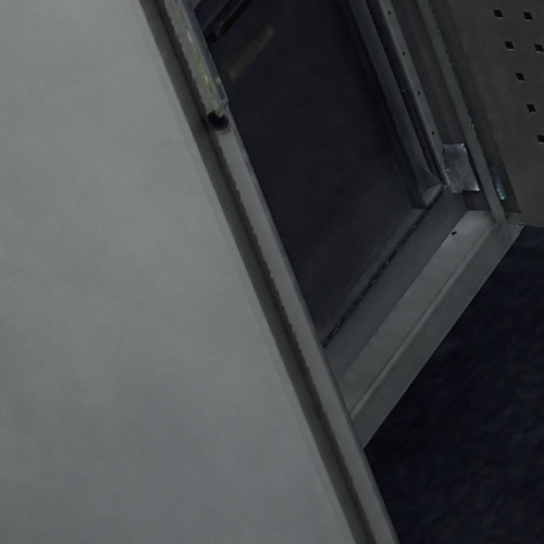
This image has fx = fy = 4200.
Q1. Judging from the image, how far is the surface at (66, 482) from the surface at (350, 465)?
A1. About 0.22m

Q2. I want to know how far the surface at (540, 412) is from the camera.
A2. About 4.17m

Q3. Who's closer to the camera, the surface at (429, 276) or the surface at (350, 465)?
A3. The surface at (350, 465)

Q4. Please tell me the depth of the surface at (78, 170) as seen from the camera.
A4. About 2.95m

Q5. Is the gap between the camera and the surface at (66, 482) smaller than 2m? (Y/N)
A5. N

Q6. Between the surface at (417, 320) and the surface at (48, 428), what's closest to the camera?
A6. The surface at (48, 428)

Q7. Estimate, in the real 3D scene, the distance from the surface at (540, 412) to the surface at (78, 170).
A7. About 1.30m

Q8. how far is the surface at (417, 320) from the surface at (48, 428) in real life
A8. About 1.25m

